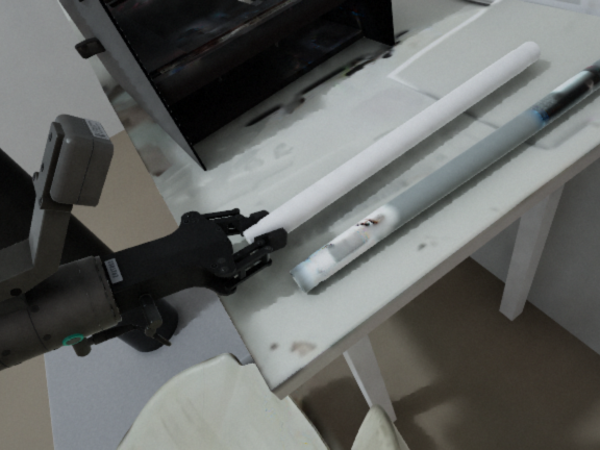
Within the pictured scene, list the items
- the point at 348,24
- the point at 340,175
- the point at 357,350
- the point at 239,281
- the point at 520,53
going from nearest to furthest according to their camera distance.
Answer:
the point at 239,281
the point at 340,175
the point at 520,53
the point at 357,350
the point at 348,24

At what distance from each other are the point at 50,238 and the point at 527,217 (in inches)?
29.51

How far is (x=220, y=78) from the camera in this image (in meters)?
0.626

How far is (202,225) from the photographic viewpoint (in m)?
0.349

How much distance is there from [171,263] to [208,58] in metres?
0.252

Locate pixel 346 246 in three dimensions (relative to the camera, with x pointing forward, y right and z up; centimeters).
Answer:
(33.4, 4.0, -1.8)

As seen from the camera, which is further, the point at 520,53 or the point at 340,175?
the point at 520,53

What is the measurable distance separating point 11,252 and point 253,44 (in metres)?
0.335

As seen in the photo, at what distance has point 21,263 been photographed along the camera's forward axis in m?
0.248

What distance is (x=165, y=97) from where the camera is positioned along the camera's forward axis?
43.5cm

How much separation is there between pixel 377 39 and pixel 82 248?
0.622 m

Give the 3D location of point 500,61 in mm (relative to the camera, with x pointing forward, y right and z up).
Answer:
(421, 222, 180)

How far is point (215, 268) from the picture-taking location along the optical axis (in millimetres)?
309

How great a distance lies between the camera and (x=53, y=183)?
0.220 m

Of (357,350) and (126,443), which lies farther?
(126,443)

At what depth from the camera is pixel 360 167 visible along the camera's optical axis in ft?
1.238

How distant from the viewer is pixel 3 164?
0.599 metres
